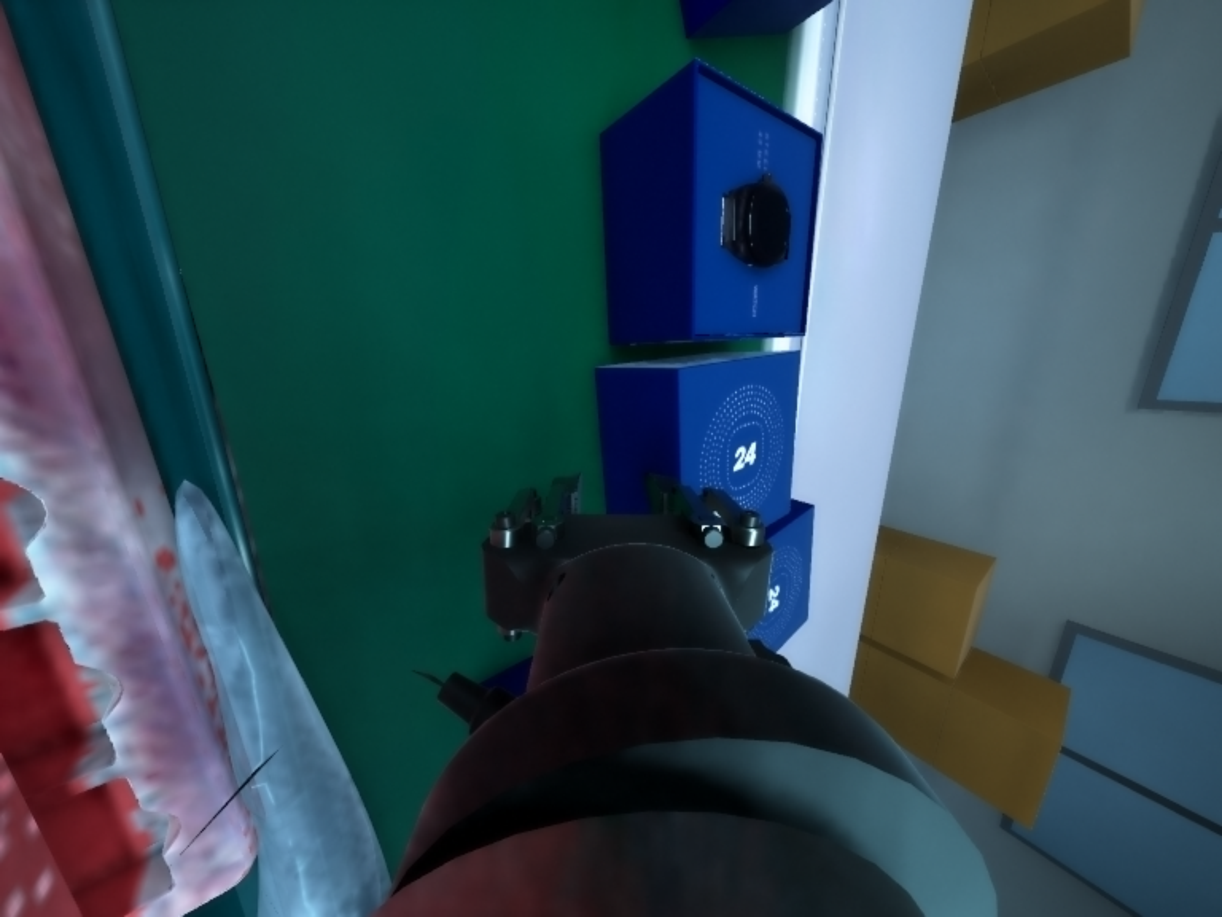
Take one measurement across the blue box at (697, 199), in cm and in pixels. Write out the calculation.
Physical size ≈ 14.2 cm
Endpoints: (603, 203), (817, 194)
Size in pixels = sqrt((817 - 603)^2 + (203 - 194)^2) = 214 px
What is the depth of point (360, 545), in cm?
19.3
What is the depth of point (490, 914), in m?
0.026
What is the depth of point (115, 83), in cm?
12.2
